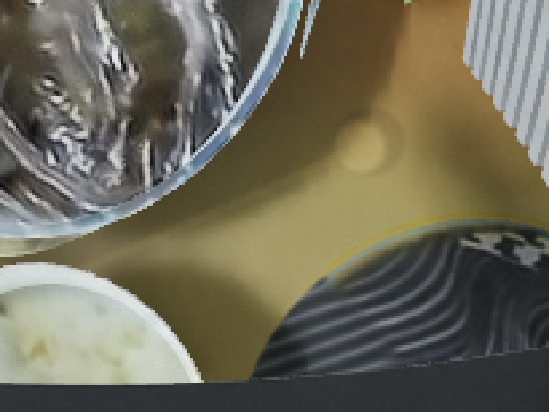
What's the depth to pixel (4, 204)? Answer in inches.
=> 7.9 in
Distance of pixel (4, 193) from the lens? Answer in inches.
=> 7.8 in
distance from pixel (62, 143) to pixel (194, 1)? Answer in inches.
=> 2.3 in
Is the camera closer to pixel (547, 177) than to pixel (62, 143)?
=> yes
